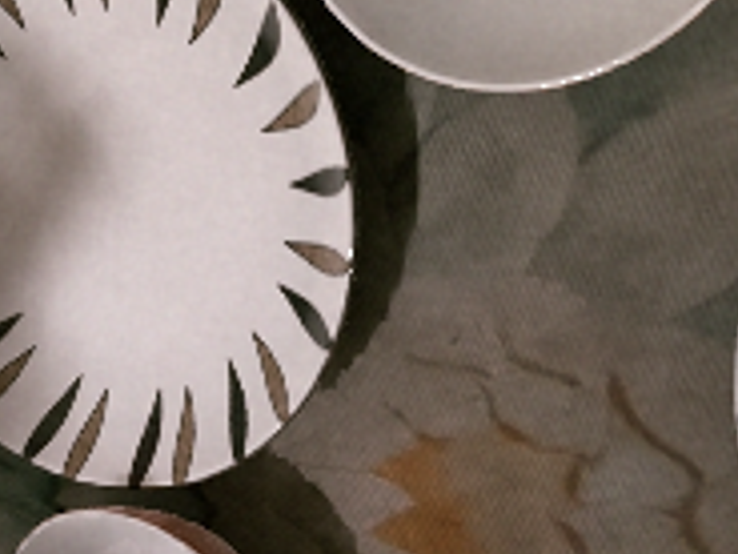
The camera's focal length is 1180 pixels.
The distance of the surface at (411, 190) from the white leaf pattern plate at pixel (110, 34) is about 10.7cm.
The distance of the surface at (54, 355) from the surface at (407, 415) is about 12.9cm.
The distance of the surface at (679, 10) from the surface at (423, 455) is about 15.9cm.
